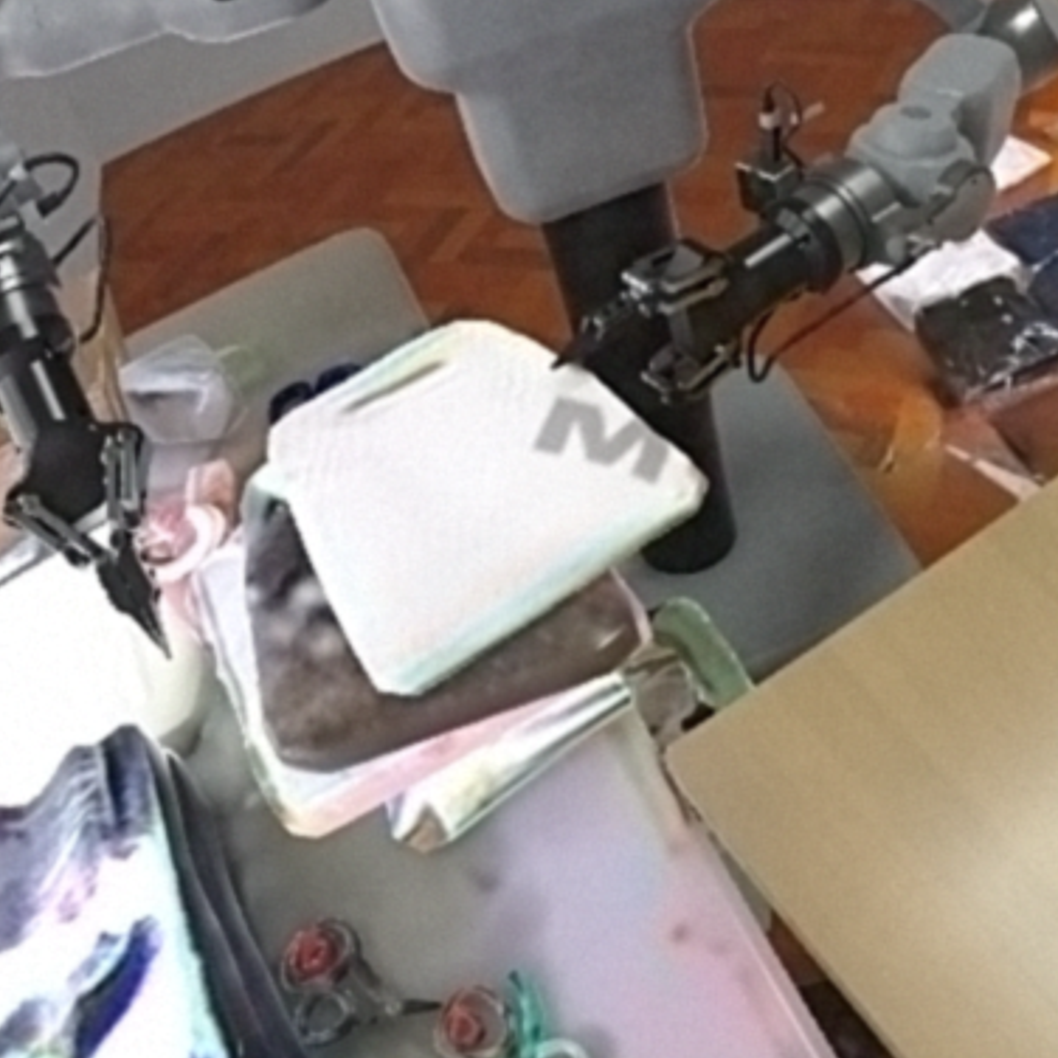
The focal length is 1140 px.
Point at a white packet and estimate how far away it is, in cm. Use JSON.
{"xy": [488, 507], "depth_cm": 60.5}
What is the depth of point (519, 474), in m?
0.62
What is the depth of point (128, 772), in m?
0.62
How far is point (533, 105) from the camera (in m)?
0.87
